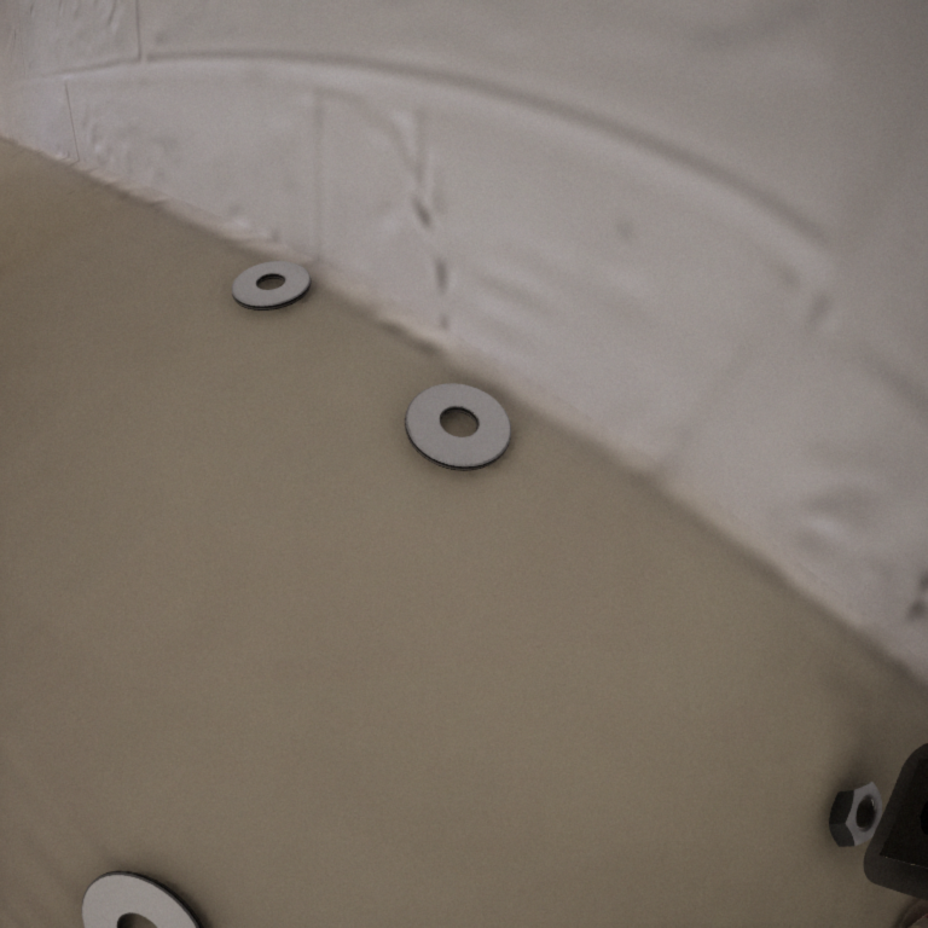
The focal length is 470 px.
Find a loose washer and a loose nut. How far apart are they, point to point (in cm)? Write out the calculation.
Loose washer: pixel (427, 406), depth ~ 8.9 cm
Loose nut: pixel (850, 805), depth ~ 5.0 cm
Gap across the image ~ 10.8 cm
Depth gap = 8.9 - 5.0 = 3.9 cm
Distance = sqrt(gap across the image**2 + depth gap**2) = sqrt(10.8**2 + 3.9**2) = 11.5 cm
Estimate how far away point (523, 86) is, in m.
0.06
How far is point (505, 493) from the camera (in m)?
0.08
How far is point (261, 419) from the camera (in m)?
0.08
